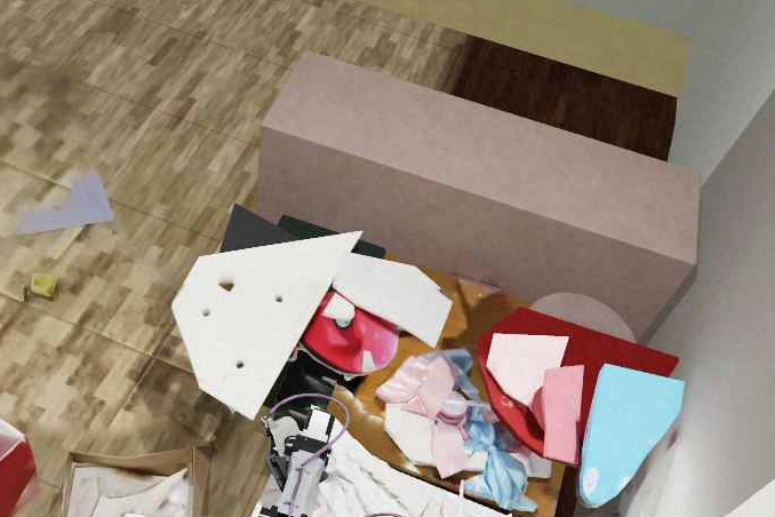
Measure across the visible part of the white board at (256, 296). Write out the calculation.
Real size: about 30.9 cm
Edges: (196, 261), (306, 325)
Size in pixels = sqrt((306 - 196)^2 + (325 - 261)^2) = 127 px
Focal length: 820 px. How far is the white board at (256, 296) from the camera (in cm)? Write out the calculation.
Depth = focal length * real size / size in pixels = 820 * 30.9 / 127 = 199.5 cm
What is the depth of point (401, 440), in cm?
193.9
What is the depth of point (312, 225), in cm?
231.9
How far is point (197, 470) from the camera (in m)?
2.133
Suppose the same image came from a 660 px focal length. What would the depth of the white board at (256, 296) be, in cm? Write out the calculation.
Depth = focal length * real size / size in pixels = 660 * 30.9 / 127 = 160.6 cm
